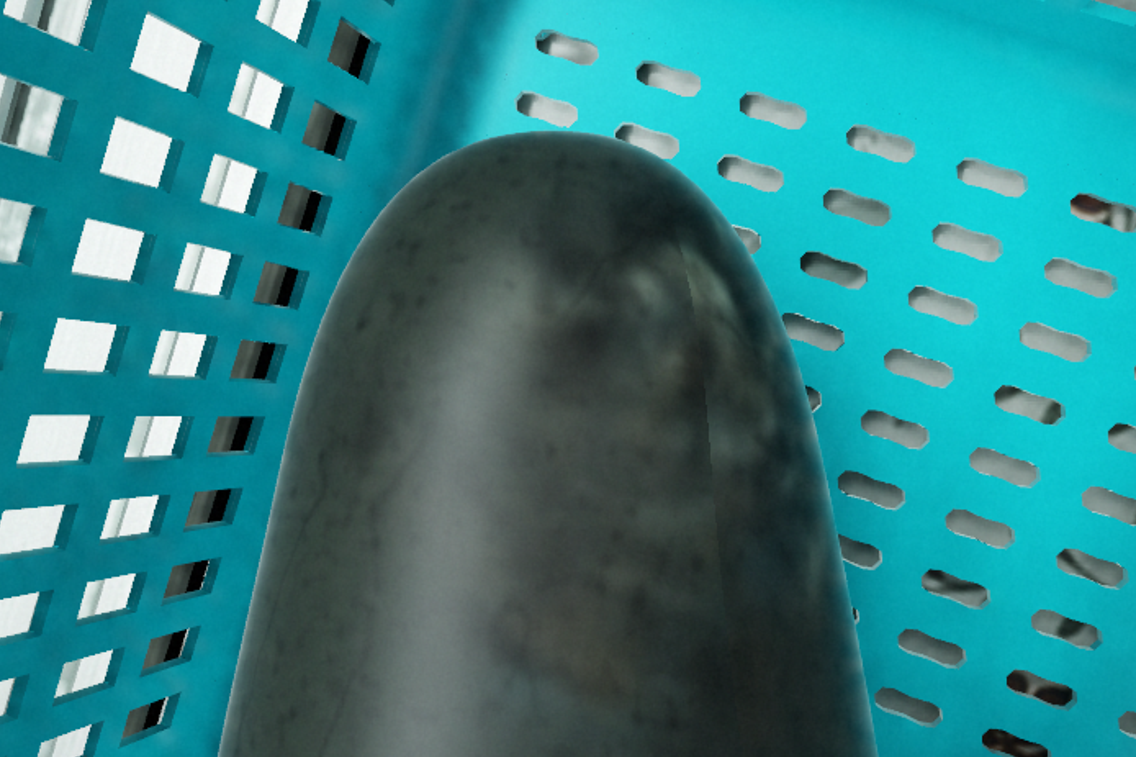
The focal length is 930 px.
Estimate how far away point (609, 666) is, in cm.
6.1
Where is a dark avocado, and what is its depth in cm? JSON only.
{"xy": [596, 738], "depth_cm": 6.0}
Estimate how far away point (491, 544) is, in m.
0.063
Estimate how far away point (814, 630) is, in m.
0.068
